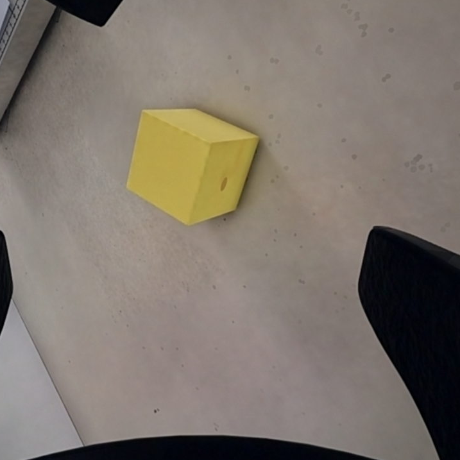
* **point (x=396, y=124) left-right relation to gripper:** right
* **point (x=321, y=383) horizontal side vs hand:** right
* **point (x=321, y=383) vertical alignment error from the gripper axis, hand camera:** 18 centimetres down
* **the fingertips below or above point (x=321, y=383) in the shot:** above
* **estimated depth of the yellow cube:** 28 centimetres
